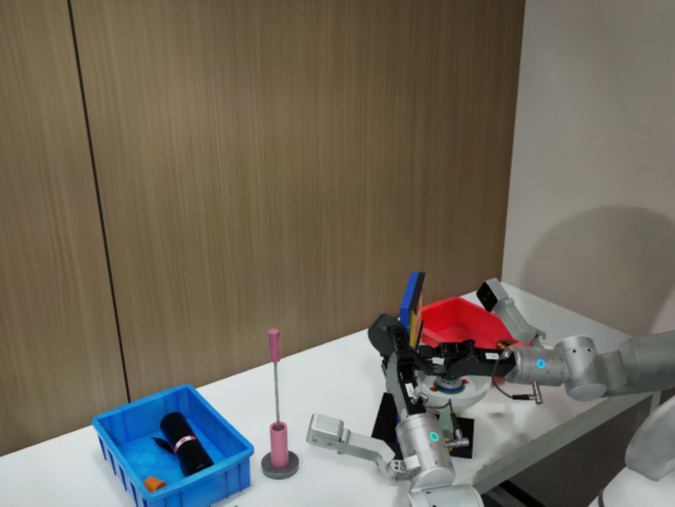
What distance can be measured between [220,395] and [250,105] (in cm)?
55.8

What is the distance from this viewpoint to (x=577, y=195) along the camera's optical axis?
155.1cm

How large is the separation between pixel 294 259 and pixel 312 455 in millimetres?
416

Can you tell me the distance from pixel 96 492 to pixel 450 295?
0.970 meters

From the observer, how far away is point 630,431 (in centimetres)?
156.7

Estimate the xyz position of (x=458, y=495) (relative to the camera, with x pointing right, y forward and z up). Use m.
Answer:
(0.143, 0.787, -0.285)

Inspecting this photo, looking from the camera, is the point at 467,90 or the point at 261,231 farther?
the point at 467,90

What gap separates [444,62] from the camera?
146.2 centimetres

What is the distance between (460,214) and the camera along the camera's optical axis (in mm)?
1632

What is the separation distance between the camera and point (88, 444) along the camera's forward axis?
1159mm

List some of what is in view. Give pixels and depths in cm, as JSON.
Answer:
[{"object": "black roll", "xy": [180, 442], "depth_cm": 109.0}, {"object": "holder", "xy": [278, 460], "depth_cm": 107.7}, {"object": "rod", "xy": [273, 346], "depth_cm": 100.8}]

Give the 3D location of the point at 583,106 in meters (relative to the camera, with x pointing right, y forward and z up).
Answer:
(0.549, 1.489, 0.329)

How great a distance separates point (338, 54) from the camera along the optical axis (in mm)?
1297

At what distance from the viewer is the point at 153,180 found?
115.1 centimetres

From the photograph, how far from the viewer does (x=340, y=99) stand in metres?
1.330

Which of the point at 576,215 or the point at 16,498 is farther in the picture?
the point at 576,215

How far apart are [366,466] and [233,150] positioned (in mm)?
605

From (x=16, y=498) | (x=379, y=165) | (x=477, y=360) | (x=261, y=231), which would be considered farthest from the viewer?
(x=379, y=165)
